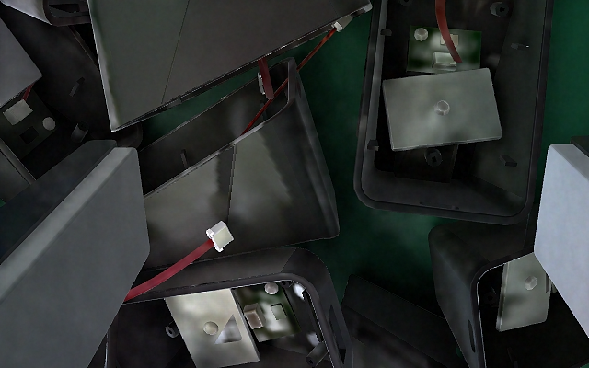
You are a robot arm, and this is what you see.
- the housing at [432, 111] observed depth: 15.3cm
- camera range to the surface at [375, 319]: 16.7cm
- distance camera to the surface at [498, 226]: 16.5cm
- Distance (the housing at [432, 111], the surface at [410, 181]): 2.1cm
